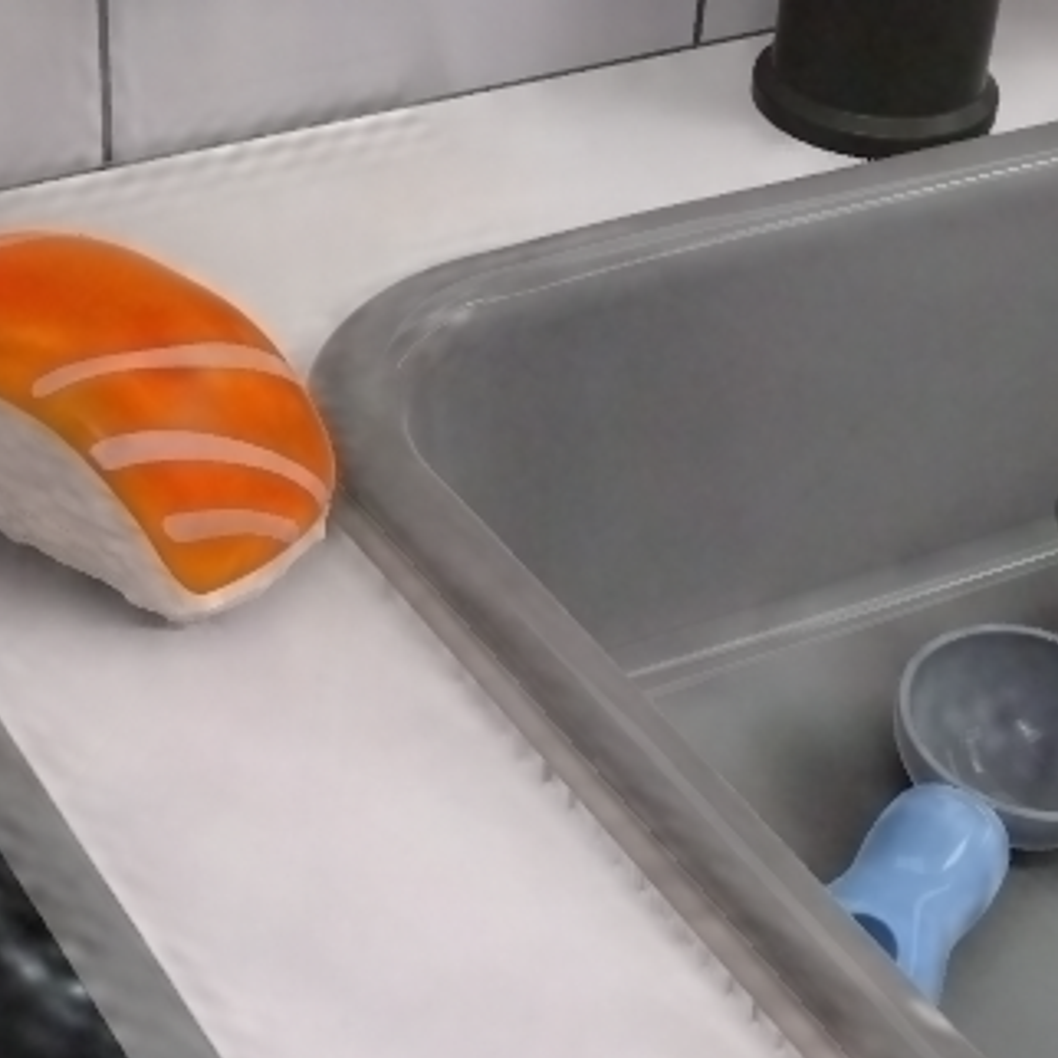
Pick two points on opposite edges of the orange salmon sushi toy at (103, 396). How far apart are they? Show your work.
True size ≈ 3.4 cm
Opposite edges: (28, 541), (171, 269)
Size in the image = sqrt((171 - 28)^2 + (541 - 269)^2) = 307 px
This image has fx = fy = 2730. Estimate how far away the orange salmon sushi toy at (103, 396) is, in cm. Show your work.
Depth = focal length * true size / size in the image = 2730 * 3.4 / 307 = 30.2 cm
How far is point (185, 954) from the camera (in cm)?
26.3
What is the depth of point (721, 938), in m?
0.266
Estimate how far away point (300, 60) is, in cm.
38.8
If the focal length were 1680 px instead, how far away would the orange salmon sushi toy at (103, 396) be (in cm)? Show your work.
Depth = focal length * true size / size in the image = 1680 * 3.4 / 307 = 18.6 cm
